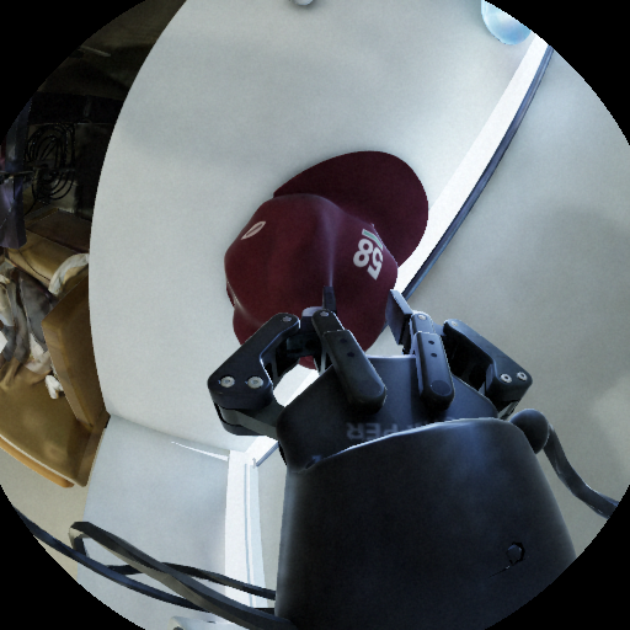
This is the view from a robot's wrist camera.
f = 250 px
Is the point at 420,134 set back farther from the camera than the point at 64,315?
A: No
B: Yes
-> A
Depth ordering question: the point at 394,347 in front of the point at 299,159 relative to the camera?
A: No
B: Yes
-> A
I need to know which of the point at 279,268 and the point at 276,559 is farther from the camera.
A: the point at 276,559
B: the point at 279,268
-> A
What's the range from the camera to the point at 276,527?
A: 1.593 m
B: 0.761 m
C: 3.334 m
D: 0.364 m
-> D
